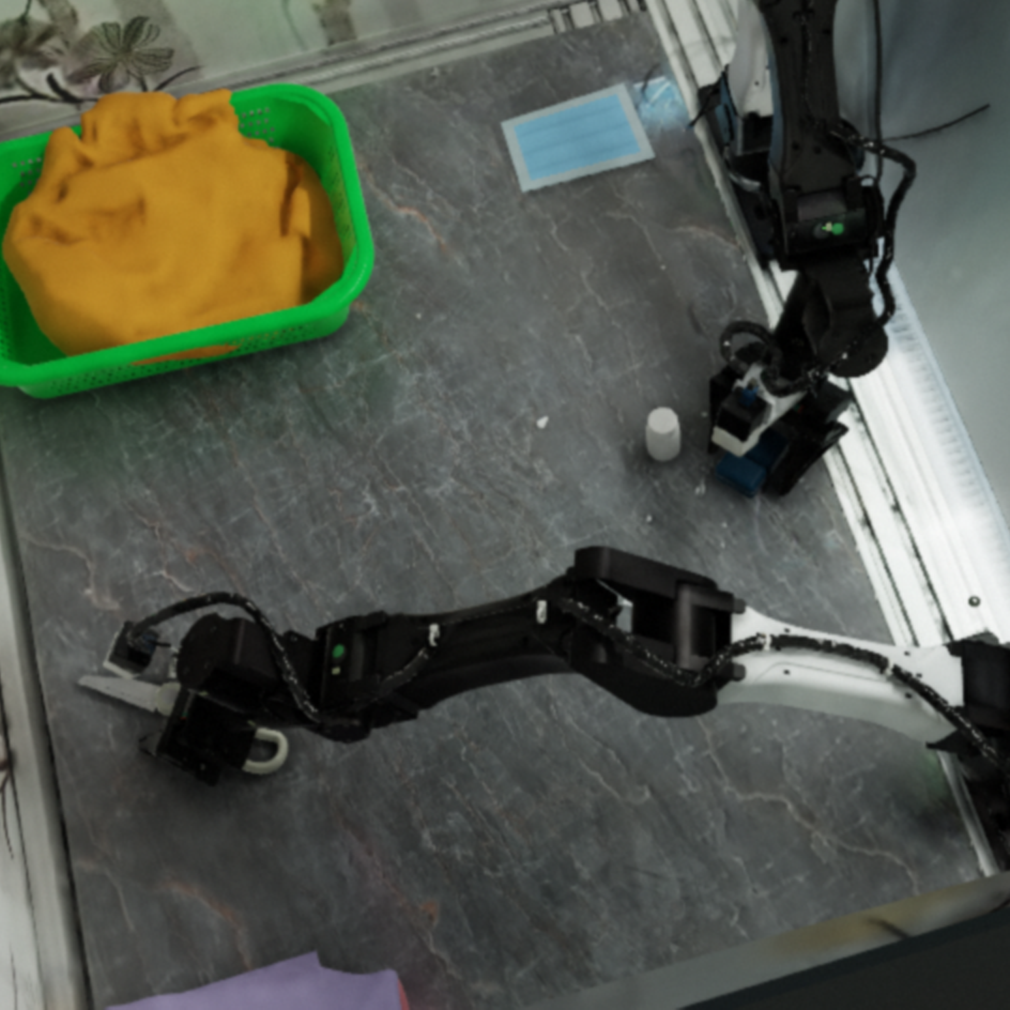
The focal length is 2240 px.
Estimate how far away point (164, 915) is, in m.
1.81
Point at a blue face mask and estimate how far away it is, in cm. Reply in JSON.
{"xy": [575, 136], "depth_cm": 219.0}
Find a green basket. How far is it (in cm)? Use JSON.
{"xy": [49, 368], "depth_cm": 197.0}
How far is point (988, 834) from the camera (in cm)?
179.1
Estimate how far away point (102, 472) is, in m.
2.03
